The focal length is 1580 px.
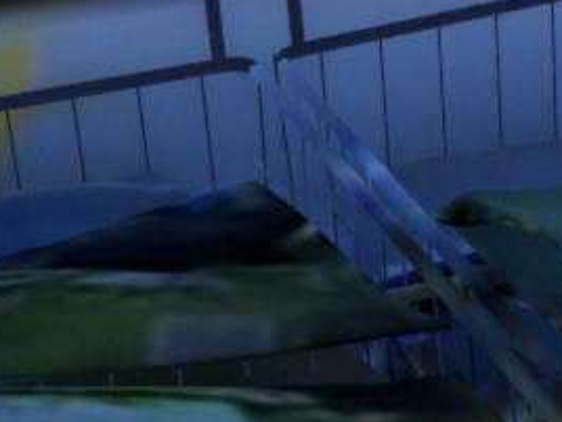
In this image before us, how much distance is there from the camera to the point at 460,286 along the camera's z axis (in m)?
0.447

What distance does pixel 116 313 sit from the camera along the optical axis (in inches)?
15.70

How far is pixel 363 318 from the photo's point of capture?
1.308 ft

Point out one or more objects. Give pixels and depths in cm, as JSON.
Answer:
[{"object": "green frozen bag", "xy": [160, 261], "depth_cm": 43.2}]

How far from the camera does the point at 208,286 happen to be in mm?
412

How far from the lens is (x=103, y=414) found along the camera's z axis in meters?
0.350

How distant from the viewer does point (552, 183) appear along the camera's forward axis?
57.1 cm

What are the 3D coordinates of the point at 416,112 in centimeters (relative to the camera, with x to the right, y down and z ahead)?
(5.2, -3.8, 61.8)

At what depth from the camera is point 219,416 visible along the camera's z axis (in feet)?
1.167

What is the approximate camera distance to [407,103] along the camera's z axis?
616mm

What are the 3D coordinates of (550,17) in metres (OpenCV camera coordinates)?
(0.105, -0.075, 0.621)
